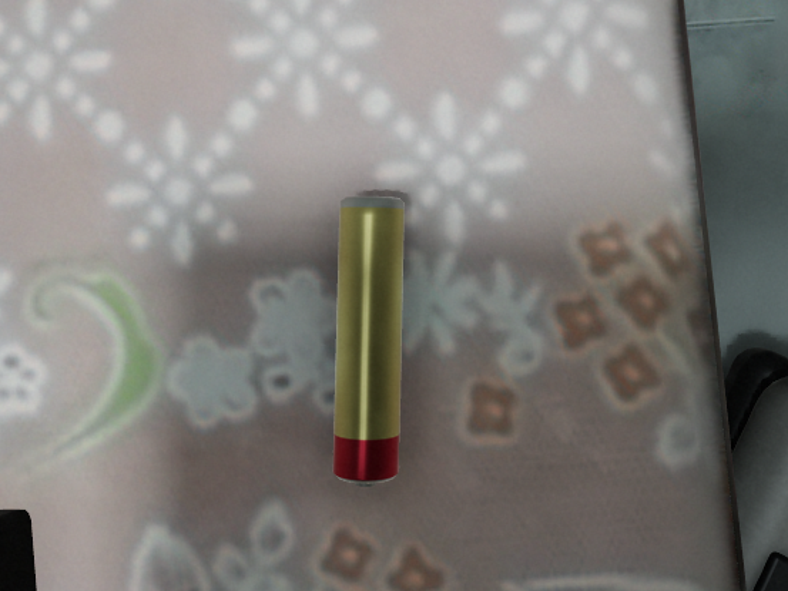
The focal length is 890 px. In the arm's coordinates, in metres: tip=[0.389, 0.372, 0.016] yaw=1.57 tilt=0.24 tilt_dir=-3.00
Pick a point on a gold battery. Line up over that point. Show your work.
Gold battery: at (356, 362)
Spot straight below the gripper: (454, 461)
Gap right in the picture ≈ -0.014 m
Gap up in the picture ≈ 0.017 m
Picture right, in the arm's axes = (cos(yaw), sin(yaw)) = (cos(1.57), sin(1.57)) = (0.001, 1.000)
Picture up, in the arm's axes = (-sin(yaw), cos(yaw)) = (-1.000, 0.001)
Move = gap right × picture right + gap up × picture up = -0.014 × (0.001, 1.000) + 0.017 × (-1.000, 0.001) = (-0.017, -0.014) m
New position = tip + move = (0.389, 0.372) + (-0.017, -0.014) = (0.372, 0.358) m
Length of the move = √((-0.017)² + (-0.014)²) = 0.022 m
Lined up already (within 0.02 m)? 0.022 ≥ 0.02, so no
